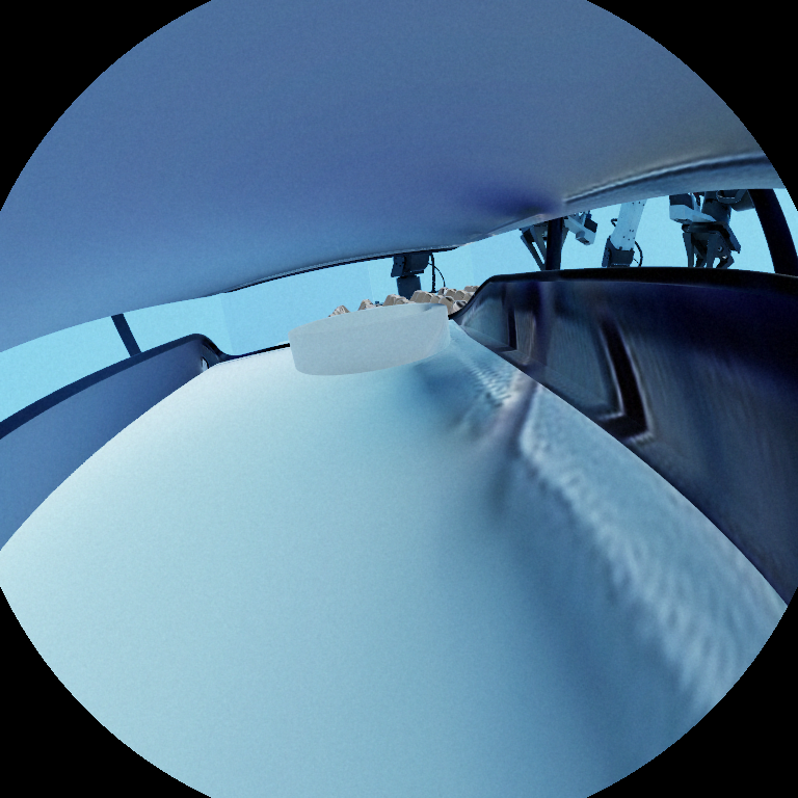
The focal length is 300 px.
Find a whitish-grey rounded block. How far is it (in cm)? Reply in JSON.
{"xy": [388, 346], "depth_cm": 12.6}
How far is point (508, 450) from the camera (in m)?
0.061
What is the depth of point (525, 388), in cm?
9.0
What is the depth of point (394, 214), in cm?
9.2
